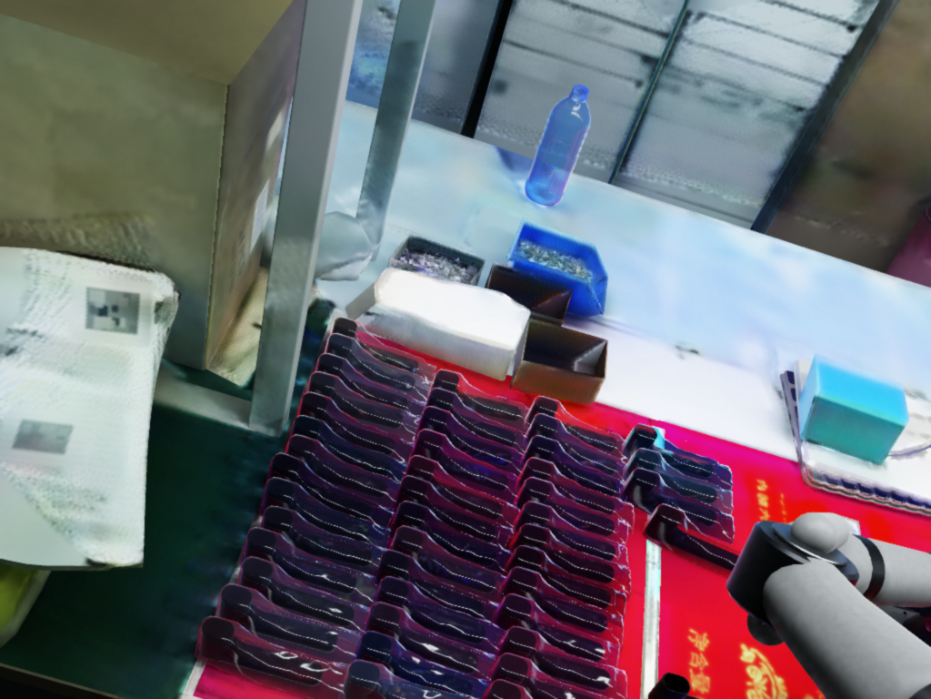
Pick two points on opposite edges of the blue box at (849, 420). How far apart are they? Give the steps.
True size: about 13.5 cm
Edge pixels: (839, 452), (867, 371)
Apparent size = sqrt((867 - 839)^2 + (452 - 371)^2) = 86 px
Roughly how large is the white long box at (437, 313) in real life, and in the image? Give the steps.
True size: about 23.7 cm
Edge pixels: (366, 288), (519, 342)
Apparent size = sqrt((519 - 366)^2 + (342 - 288)^2) = 162 px
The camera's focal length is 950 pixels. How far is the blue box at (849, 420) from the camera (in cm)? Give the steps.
Depth = focal length * true size / apparent size = 950 * 13.5 / 86 = 149.1 cm
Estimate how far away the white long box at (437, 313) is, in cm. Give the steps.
Depth = focal length * true size / apparent size = 950 * 23.7 / 162 = 139.0 cm
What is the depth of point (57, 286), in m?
1.088
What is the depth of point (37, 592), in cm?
101.1
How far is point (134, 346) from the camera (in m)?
1.080
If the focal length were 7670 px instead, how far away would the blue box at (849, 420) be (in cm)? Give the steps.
Depth = focal length * true size / apparent size = 7670 * 13.5 / 86 = 1204.0 cm
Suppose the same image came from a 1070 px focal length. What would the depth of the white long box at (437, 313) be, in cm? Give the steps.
Depth = focal length * true size / apparent size = 1070 * 23.7 / 162 = 156.5 cm
